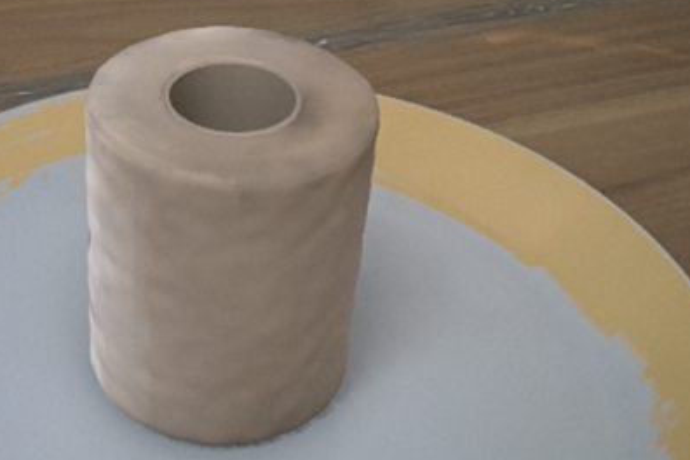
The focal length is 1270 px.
How long is the tan roll at (206, 257), as best you can tell?
about 4.2 in
teleop here, will the tan roll at (206, 257) fit between the pads at 1.4 in open? Reply YES or NO.
NO
